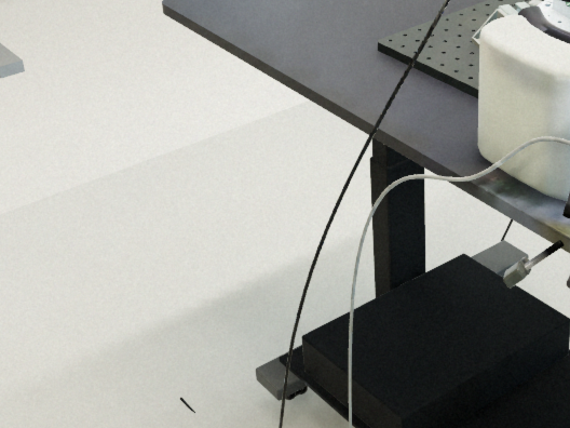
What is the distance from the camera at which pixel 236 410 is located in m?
1.882

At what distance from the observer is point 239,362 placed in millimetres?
1986

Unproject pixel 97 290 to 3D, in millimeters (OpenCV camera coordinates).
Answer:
(-370, 150, 2202)

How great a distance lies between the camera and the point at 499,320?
68.69 inches

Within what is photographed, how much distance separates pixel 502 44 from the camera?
3.453 feet

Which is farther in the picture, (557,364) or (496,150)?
(557,364)

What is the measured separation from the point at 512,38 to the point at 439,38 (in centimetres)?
33.5

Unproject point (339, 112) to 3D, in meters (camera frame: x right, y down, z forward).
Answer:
(0.065, -0.120, 1.283)

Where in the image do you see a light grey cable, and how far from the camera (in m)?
[568,142], 0.989 m

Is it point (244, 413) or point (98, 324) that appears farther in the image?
point (98, 324)

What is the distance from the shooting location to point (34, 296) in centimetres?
219.9

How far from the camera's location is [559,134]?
40.42 inches

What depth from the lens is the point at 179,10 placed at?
1.566 metres

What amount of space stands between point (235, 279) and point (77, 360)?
0.355 meters

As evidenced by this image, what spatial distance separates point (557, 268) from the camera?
215.6cm

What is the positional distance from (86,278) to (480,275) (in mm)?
832

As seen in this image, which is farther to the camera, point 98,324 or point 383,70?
point 98,324

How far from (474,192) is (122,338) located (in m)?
1.105
